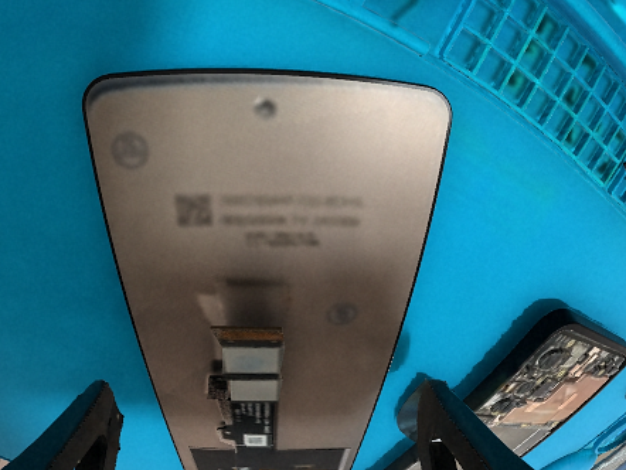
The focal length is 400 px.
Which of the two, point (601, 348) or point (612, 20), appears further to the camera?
point (601, 348)

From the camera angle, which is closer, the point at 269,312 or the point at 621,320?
the point at 269,312

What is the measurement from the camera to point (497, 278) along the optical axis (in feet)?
0.33

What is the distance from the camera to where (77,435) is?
0.07 meters

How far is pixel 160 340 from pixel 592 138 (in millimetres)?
124

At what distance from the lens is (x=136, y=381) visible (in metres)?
0.11

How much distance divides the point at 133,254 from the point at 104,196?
0.052ft

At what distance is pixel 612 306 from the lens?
0.377ft

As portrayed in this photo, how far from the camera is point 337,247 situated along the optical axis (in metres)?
0.09

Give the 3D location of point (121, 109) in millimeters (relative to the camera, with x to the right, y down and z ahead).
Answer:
(-36, -25, 68)

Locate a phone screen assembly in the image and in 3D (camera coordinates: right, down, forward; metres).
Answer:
[228, 167], at (-0.016, -0.013, 0.077)

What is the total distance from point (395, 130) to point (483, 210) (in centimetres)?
3.1

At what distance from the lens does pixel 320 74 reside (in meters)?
0.07

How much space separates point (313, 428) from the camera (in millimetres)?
129

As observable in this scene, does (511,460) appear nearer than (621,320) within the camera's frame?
Yes

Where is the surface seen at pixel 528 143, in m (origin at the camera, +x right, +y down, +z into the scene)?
(0.050, -0.022, 0.082)

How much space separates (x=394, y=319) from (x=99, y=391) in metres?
0.08

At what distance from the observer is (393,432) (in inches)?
5.49
